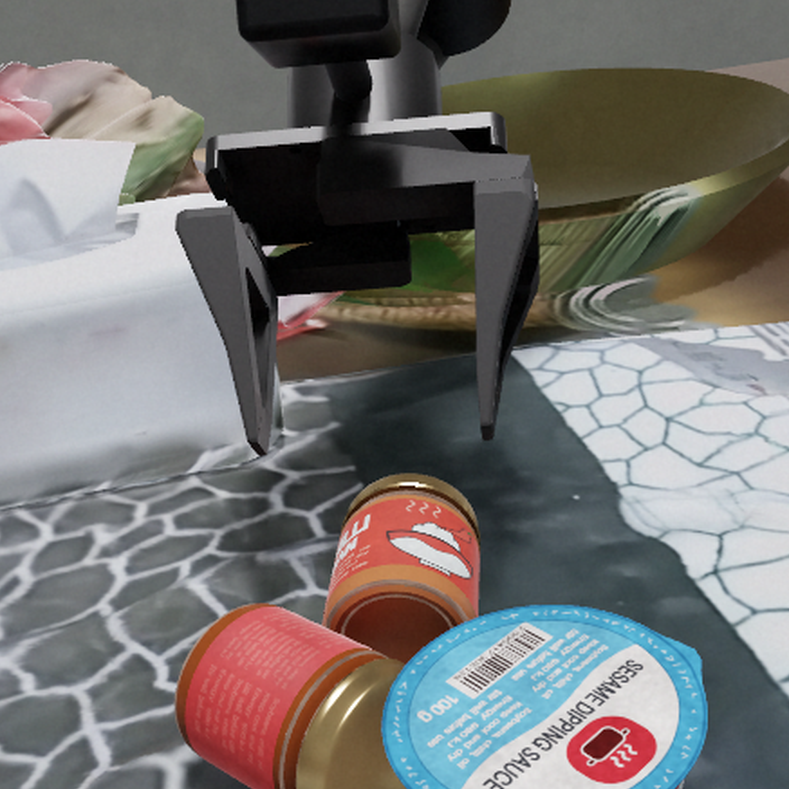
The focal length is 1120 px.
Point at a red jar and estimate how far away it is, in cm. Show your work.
Pixel: (268, 654)
Opposite edges: (228, 774), (306, 619)
Span in pixels = √((306 − 228)² + (774 − 619)²) = 174 px
Real span ≈ 4.7 cm
Distance = focal length × real span ÷ span in pixels = 1120 × 4.7 ÷ 174 = 30.3 cm
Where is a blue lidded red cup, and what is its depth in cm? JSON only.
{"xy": [524, 761], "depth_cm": 26.8}
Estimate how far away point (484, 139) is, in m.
0.376
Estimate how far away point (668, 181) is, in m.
0.772
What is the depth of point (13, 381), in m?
0.464
